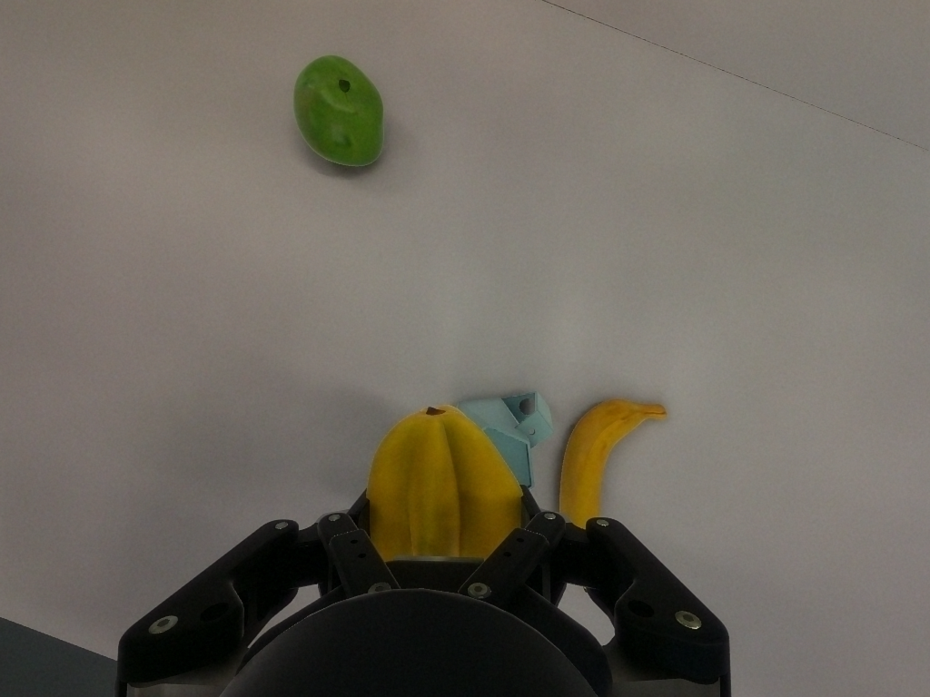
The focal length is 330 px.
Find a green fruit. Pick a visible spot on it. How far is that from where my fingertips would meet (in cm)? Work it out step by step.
Where the fingertips would meet: pixel (448, 498), depth ≈ 18.6 cm
Green fruit: pixel (351, 135), depth ≈ 29.8 cm
Ahead = object depth − fingertip depth = 29.8 − 18.6 = 11.2 cm
Right of the fingertips ≈ -9.3 cm
Down from the fingertips ≈ -27.3 cm
Straight-line distance = √(ahead² + right² + down²) = √(11.2² + (-9.3)² + (-27.3)²) = 30.9 cm
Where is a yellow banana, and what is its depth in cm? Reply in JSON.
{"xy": [605, 422], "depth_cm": 32.1}
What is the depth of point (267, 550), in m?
0.114
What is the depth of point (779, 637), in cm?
34.7
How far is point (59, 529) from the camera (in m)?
0.338
